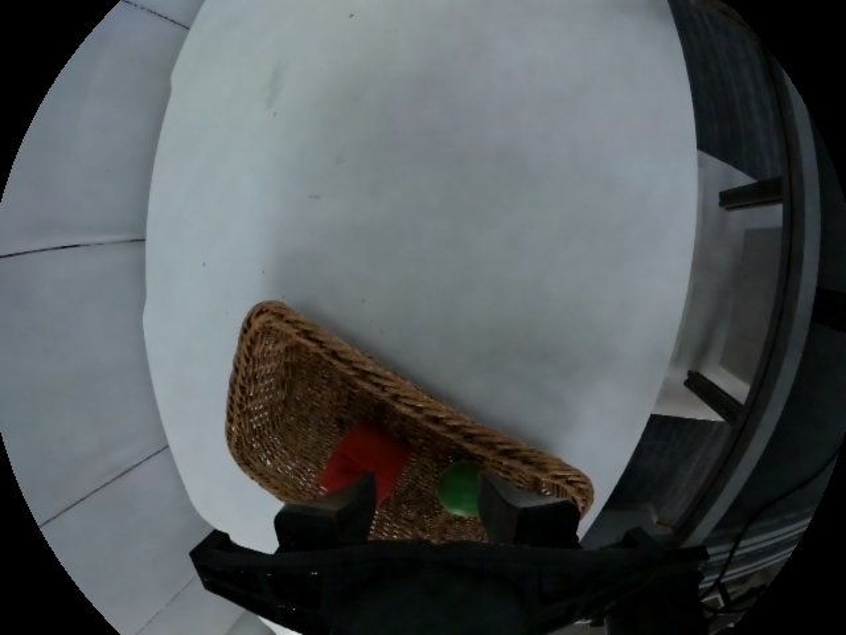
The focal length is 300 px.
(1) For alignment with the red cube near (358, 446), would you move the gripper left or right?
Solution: left
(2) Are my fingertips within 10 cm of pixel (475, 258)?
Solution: No.
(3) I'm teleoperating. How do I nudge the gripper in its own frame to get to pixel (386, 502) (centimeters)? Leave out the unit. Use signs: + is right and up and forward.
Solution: (-3.8, -8.3, 11.4)
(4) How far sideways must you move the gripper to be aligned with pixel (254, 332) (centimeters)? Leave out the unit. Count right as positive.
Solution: -12.5
